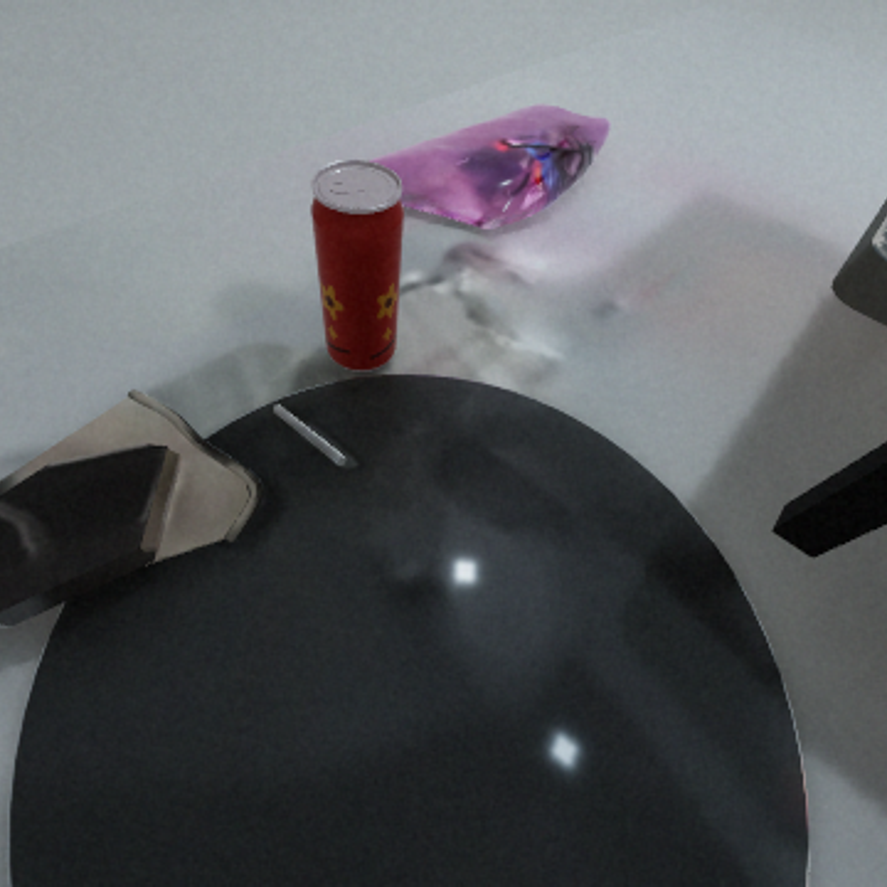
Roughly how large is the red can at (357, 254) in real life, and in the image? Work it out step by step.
True size ≈ 14.4 cm
Opposite edges: (357, 160), (357, 372)
Size in pixels = 372 − 160 = 212 px
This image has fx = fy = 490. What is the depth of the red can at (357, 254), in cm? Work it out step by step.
Distance from the camera = focal length × true size / size in pixels = 490 × 14.4 / 212 = 33.3 cm
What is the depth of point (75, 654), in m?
0.26
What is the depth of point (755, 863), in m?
0.23
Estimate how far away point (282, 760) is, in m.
0.21
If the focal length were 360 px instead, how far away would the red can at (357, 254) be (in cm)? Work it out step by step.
Distance from the camera = focal length × true size / size in pixels = 360 × 14.4 / 212 = 24.5 cm
